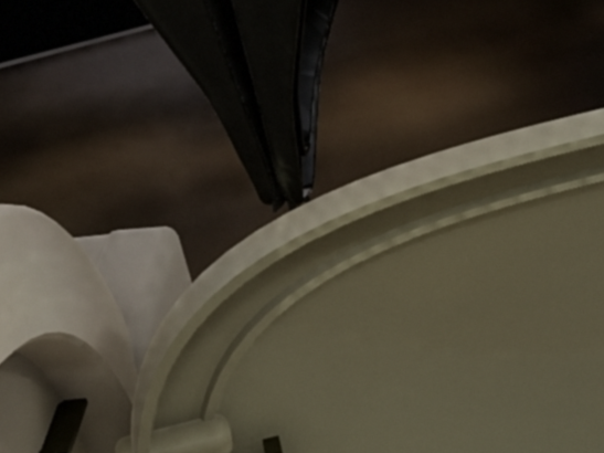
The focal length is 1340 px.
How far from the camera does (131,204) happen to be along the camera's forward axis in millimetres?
572

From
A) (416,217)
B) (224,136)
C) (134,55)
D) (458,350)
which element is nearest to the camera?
(416,217)

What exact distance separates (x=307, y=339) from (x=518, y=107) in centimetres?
37.8

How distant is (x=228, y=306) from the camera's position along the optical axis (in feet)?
0.741

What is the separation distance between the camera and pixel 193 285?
0.728 feet

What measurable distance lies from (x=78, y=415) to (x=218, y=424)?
0.082ft

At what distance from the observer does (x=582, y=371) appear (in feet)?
0.824

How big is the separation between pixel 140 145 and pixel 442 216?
400 mm

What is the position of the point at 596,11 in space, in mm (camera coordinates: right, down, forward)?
(145, -106, 649)

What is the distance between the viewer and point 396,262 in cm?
22.7

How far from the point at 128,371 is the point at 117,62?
0.439 meters

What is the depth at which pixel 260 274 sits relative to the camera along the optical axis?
0.731ft

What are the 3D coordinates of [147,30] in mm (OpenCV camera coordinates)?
(-79, -100, 691)

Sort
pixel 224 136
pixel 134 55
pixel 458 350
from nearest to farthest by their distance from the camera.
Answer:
pixel 458 350
pixel 224 136
pixel 134 55

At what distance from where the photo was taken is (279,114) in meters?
0.332

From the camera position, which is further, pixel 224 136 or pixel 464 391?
pixel 224 136

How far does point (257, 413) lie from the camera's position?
24.2 centimetres

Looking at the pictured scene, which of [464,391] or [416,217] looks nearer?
[416,217]

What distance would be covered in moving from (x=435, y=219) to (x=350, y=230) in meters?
0.014

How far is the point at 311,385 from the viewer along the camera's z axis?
24.0cm

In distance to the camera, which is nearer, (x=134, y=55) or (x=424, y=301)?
(x=424, y=301)

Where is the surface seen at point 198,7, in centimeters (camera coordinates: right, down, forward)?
(-2.4, -5.2, 31.7)

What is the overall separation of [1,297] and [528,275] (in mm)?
90
